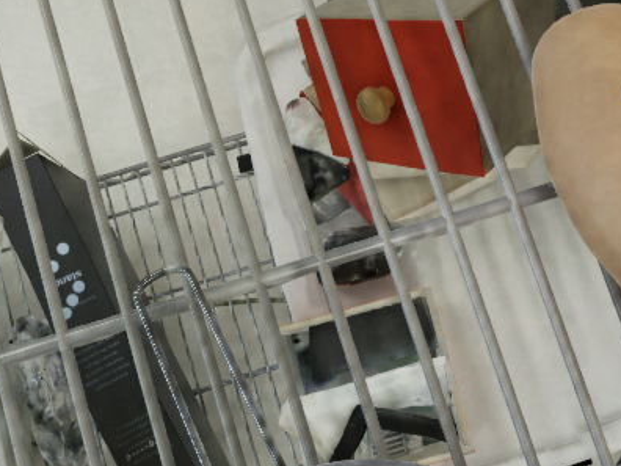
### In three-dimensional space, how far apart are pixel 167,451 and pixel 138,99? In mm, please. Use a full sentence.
In the real scene, pixel 167,451 and pixel 138,99 are separated by 107 mm, point to point.

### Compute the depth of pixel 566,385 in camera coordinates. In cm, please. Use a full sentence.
Pixel 566,385 is at a depth of 60.8 cm.

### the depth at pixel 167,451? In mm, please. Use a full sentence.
Looking through the camera, pixel 167,451 is about 207 mm away.

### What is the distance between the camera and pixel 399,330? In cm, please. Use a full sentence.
From the lens, pixel 399,330 is about 57.1 cm away.

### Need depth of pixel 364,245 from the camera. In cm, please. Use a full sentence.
Pixel 364,245 sits 21.5 cm from the camera.

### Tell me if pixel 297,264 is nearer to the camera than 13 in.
Yes

